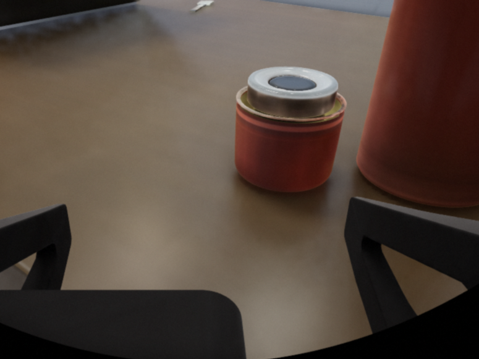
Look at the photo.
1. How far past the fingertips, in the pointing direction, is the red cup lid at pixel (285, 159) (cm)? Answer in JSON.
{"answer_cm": 10.7}
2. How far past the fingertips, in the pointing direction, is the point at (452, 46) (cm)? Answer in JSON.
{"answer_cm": 9.6}
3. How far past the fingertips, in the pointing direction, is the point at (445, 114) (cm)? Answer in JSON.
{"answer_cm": 9.5}
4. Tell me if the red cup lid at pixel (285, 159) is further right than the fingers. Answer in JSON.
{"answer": true}
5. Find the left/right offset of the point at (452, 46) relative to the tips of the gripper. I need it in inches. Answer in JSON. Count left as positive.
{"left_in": -4.6}
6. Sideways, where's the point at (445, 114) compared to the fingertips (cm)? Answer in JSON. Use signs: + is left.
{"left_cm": -12.2}
